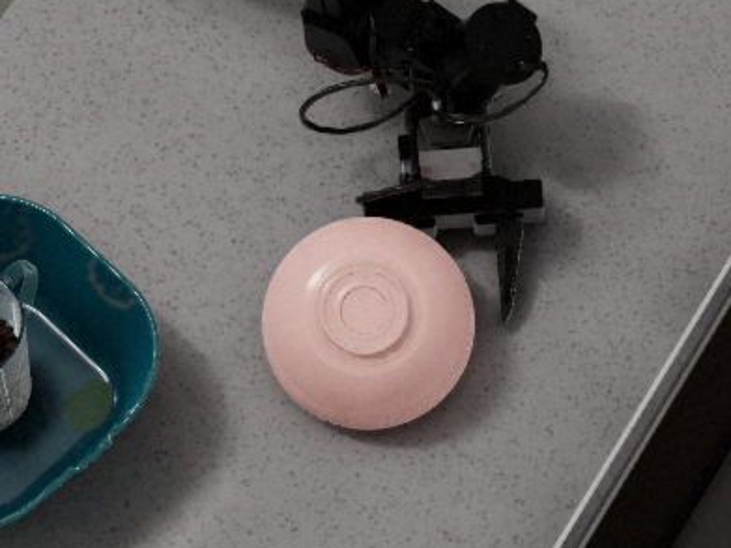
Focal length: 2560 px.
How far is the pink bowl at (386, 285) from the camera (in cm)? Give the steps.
Actual size: about 14.4 cm
Edges: (368, 217), (368, 430)
Size in pixels = 430 - 217 = 213 px
Distance = focal length * actual size / size in pixels = 2560 * 14.4 / 213 = 173.1 cm
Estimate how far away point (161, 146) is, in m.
1.840
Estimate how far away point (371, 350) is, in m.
1.680
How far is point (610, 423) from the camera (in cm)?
176.1
